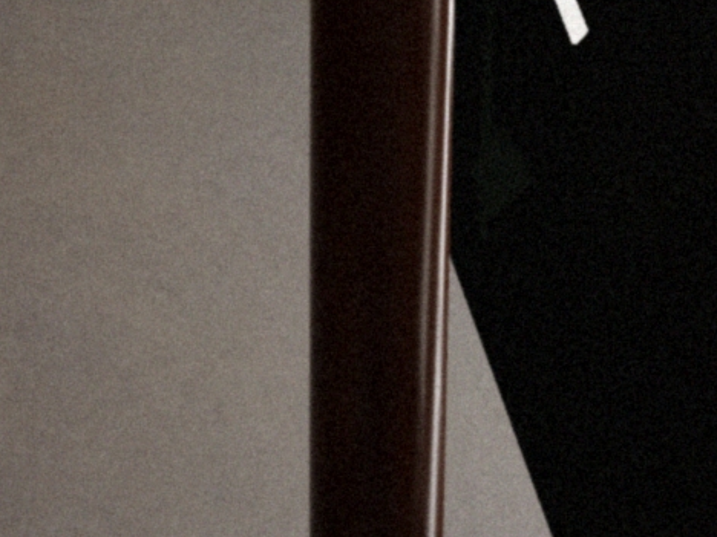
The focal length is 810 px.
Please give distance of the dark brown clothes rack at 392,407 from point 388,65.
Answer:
2.2 in
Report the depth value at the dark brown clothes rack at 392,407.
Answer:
5.3 in
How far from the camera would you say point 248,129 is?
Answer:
62.1 in
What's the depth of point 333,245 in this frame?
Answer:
5.3 in
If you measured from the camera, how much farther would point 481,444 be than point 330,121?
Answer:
48.8 in
